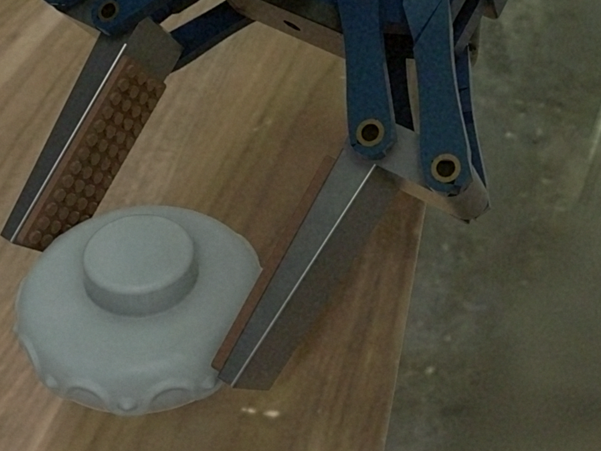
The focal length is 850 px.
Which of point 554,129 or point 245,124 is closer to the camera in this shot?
point 245,124

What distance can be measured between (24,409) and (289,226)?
14.7 cm

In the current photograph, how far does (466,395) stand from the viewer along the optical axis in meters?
1.128

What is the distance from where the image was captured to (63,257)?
0.689 feet

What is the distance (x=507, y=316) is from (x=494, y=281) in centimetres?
6.0

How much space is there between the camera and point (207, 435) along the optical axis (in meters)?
0.285

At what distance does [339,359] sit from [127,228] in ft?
0.421

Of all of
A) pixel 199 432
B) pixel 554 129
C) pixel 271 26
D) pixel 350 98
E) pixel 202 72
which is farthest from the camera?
pixel 554 129

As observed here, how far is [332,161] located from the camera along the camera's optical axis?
0.188 m

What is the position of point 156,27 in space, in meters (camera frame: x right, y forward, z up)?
(-0.037, 0.219, 0.051)

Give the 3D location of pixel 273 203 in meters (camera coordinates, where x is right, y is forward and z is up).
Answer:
(-0.012, 0.369, 0.010)

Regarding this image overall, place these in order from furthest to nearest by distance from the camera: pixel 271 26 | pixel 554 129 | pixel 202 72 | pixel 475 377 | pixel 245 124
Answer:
pixel 475 377
pixel 554 129
pixel 202 72
pixel 245 124
pixel 271 26

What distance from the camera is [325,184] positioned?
186mm

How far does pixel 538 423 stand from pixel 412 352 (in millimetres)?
202

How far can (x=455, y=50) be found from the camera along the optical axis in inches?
7.90

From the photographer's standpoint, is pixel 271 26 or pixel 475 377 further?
pixel 475 377

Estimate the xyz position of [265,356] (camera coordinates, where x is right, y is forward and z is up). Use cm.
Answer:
(-0.8, 19.0, -2.9)

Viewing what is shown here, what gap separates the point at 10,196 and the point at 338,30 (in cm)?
21.7

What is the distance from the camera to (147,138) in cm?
39.7

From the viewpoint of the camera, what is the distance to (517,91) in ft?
2.667

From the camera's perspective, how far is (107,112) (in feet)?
0.703

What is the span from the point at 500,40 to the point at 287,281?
2.142 ft
